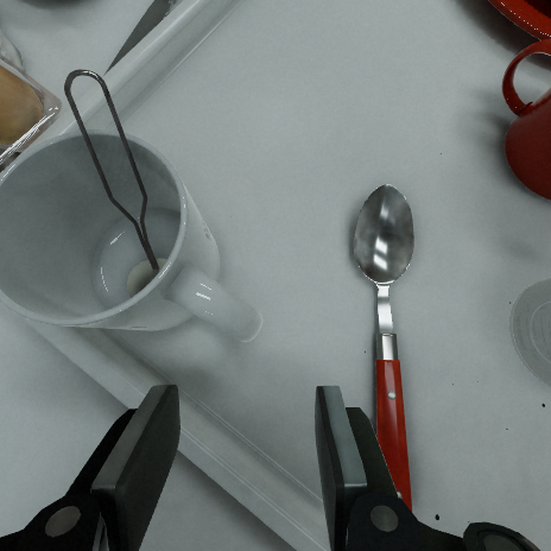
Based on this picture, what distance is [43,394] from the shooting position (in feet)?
0.712

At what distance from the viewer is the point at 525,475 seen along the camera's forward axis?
0.208 m

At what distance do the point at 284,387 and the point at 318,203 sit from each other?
0.122 meters

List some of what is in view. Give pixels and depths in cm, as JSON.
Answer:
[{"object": "spoon", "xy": [378, 228], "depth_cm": 22.5}, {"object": "small steel ladle", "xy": [143, 276], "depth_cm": 20.6}]

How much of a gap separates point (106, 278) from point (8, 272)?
3.08 inches

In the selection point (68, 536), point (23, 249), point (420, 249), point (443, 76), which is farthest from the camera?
point (443, 76)

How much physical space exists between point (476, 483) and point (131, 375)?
20.4 cm

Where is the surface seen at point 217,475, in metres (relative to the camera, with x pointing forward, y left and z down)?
(0.183, 0.029, 0.098)

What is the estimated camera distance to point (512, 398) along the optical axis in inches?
8.46

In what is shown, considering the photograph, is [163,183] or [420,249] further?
[420,249]

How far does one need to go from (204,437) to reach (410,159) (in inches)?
8.80

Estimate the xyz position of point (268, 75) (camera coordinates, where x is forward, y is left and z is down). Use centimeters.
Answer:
(25.3, 0.5, -15.9)

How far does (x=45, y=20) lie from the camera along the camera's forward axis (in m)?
0.265

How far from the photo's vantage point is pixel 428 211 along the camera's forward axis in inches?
9.24

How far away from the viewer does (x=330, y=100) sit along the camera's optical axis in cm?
24.9

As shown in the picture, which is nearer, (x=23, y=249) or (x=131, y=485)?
(x=131, y=485)

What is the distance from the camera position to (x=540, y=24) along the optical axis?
0.239 metres

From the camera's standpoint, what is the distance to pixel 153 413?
9.4 cm
